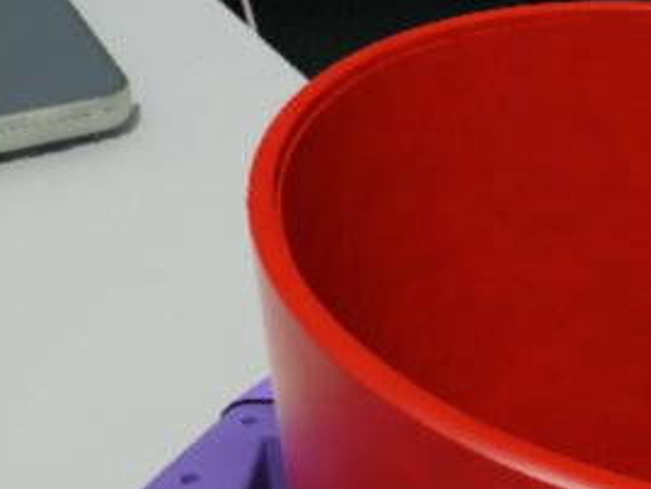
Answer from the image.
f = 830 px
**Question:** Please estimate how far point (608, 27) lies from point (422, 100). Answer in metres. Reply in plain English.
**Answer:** Estimated: 0.023 m.

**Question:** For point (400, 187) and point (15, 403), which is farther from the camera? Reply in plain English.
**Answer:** My answer is point (15, 403).

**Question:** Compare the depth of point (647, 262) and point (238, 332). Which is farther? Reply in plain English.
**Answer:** Point (238, 332) is the farther one.

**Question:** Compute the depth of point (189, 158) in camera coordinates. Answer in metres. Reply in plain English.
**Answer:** Around 0.261 m.

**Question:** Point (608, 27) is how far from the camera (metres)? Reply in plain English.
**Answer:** Close to 0.087 m.

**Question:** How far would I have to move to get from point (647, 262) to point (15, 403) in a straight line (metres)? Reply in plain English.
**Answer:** approx 0.135 m

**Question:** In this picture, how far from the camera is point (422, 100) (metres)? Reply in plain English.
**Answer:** Its depth is about 0.086 m.

